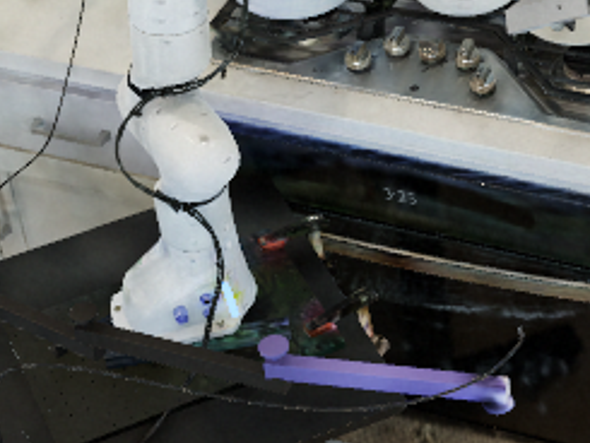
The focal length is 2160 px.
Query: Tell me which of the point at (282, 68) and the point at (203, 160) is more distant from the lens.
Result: The point at (282, 68) is further.
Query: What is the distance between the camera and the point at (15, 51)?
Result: Roughly 3.69 m.
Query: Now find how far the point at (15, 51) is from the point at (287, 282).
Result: Somewhere around 0.67 m.
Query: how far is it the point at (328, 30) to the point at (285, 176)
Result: Around 0.26 m.
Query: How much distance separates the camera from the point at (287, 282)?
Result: Maybe 3.39 m.
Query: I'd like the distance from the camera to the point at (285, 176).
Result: Maybe 3.61 m.
